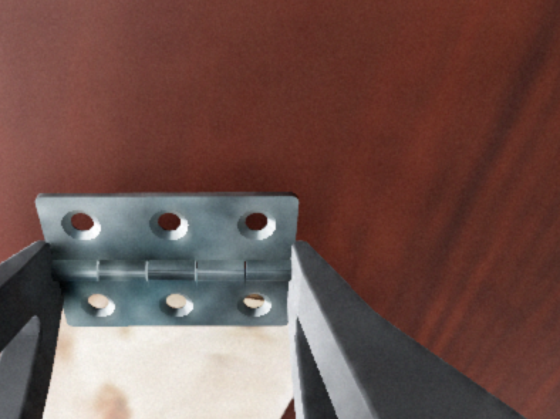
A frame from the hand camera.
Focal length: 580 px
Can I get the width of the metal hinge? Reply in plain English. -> 4.5 centimetres, roughly.
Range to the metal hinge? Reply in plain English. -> About 10.9 centimetres from the camera.
